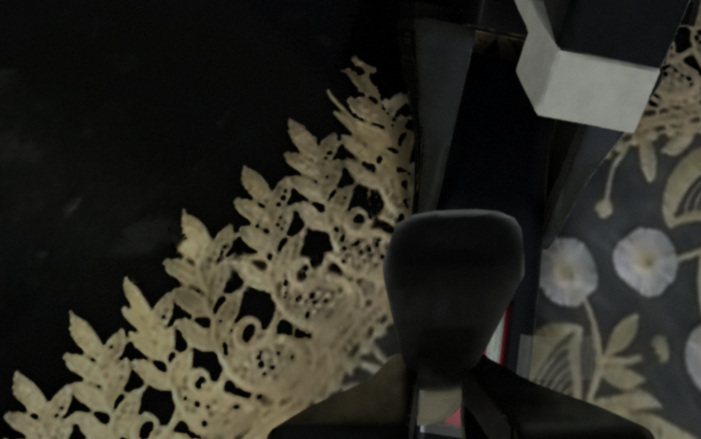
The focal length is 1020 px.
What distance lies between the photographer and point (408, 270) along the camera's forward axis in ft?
0.411

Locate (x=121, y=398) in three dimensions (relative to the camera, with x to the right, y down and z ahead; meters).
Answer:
(-0.079, 0.062, 0.356)

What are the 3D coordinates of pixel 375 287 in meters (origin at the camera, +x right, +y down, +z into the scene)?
(0.009, 0.025, 0.375)

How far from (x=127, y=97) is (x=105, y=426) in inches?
4.73

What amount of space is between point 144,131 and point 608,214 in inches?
7.06

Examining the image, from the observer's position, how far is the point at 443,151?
354 millimetres

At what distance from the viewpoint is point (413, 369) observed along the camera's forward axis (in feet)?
0.623

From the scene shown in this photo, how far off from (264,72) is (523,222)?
0.373ft

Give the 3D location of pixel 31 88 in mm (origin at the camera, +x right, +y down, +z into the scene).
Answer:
(-116, -47, 379)

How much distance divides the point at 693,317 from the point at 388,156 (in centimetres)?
13.3

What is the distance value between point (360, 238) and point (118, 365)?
9.8 centimetres

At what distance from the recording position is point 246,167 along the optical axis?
379 millimetres

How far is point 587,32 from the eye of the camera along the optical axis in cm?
26.0

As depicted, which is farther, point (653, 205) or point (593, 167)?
point (653, 205)

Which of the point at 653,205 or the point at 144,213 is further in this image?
the point at 653,205

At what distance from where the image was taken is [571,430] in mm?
139

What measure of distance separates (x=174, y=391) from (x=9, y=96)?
123 mm

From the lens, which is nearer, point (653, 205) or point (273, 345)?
point (273, 345)

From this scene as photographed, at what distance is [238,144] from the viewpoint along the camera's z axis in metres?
0.384

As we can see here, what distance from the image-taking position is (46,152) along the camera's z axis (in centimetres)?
37.4

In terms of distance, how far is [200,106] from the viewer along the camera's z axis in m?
0.386
